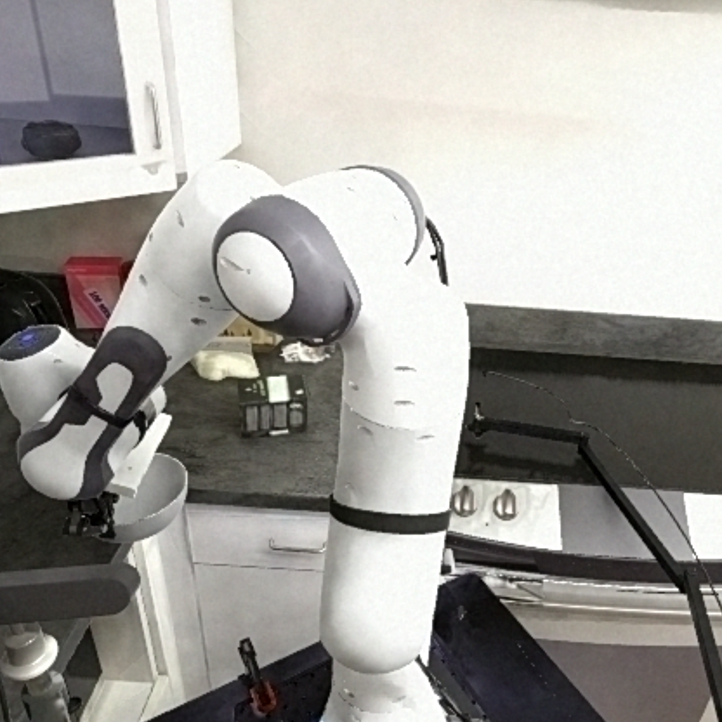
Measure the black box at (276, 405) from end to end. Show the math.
Real size ≈ 12.8 cm
Opposite edges: (239, 409), (306, 403)
Size in pixels = √((306 − 239)² + (409 − 403)²) = 67 px
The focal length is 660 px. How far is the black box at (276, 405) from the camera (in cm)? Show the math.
Distance from the camera = focal length × real size ÷ size in pixels = 660 × 12.8 ÷ 67 = 126.1 cm
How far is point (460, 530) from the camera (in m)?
1.183
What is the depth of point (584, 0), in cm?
137.1
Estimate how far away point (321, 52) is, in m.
1.426
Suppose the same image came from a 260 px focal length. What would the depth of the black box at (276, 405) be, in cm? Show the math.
Distance from the camera = focal length × real size ÷ size in pixels = 260 × 12.8 ÷ 67 = 49.7 cm
